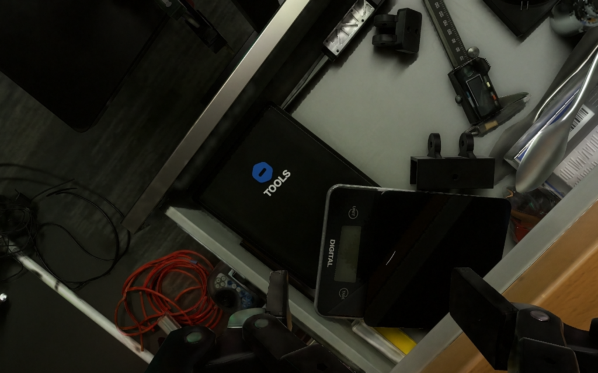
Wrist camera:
Compared with the jaws, the black pronged bracket seen at (471, 166) is off to the right.
The side-to-side move that centers the gripper on the caliper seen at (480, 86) is one hundred sixty-five millimetres to the right.
The narrow rectangular bar seen at (346, 27) is located three hundred six millimetres from the end effector's fingertips.
